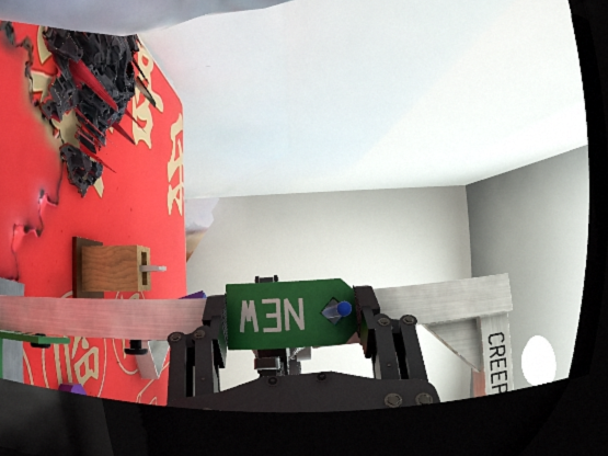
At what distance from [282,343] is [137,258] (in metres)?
0.28

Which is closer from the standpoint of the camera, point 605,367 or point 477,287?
point 605,367

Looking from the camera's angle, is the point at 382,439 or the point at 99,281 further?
the point at 99,281

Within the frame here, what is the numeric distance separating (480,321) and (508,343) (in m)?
0.02

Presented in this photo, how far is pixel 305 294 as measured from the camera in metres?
0.17

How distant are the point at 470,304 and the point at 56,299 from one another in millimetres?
236

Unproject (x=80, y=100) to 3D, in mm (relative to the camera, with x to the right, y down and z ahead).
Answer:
(-246, -139, 365)

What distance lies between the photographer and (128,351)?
0.19m

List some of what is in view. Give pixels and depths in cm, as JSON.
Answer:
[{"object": "wooden block", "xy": [119, 274], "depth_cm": 38.4}, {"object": "green tag", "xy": [264, 318], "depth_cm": 16.9}]

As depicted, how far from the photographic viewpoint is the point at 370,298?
167 millimetres

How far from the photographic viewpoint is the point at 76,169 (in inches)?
14.85

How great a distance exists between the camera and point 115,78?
399 millimetres

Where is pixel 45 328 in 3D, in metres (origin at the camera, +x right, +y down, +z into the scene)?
(-0.148, 0.060, 0.186)

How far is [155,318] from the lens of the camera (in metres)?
0.19

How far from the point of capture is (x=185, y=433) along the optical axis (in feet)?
0.06

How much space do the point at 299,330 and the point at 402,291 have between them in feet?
0.22

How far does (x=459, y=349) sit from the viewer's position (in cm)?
20.7
